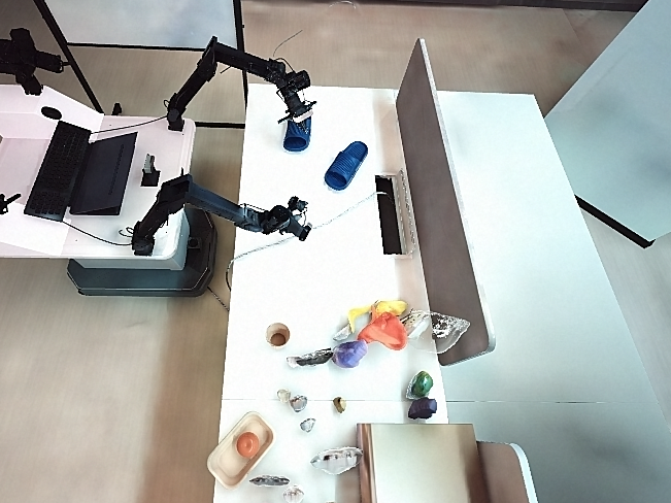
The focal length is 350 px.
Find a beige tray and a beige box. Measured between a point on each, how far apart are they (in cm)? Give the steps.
Beige tray: pixel (229, 471), depth ~ 101.6 cm
Beige box: pixel (420, 476), depth ~ 87.9 cm
Gap in the image plane ~ 50.3 cm
Depth gap = 101.6 - 87.9 = 13.7 cm
Distance = sqrt(gap in the image plane**2 + depth gap**2) = sqrt(50.3**2 + 13.7**2) = 52.1 cm
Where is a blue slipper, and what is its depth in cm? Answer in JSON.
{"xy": [349, 164], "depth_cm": 143.1}
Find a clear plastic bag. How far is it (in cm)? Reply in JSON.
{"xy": [439, 337], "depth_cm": 97.6}
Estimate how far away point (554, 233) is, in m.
1.41
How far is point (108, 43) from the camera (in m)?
1.88
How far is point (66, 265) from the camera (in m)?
2.06
